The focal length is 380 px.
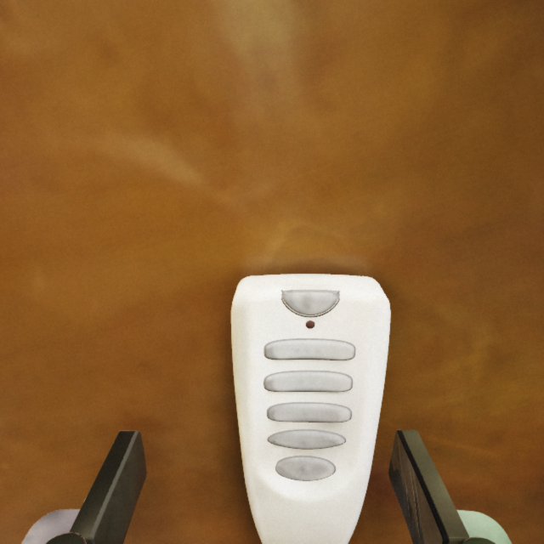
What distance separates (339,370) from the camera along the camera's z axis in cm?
12.0

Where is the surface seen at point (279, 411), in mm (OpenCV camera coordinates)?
(2, 45, 123)

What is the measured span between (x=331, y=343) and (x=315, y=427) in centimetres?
3.1

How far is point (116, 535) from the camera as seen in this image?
0.109 meters

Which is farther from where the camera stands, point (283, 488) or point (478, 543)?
point (283, 488)

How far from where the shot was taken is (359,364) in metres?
0.119

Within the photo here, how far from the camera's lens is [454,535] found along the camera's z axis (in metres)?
0.095

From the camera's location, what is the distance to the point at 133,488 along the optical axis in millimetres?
123

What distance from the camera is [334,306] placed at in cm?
11.5

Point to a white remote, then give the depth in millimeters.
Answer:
(279,342), 118 millimeters

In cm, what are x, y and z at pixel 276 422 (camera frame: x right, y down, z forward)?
(0.2, 5.0, 12.6)

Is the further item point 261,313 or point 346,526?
point 346,526

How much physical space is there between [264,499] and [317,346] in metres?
0.062

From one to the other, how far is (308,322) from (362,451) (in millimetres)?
49

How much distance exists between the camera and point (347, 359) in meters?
0.118

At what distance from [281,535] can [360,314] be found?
0.299 feet

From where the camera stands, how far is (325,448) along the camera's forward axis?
0.423 ft
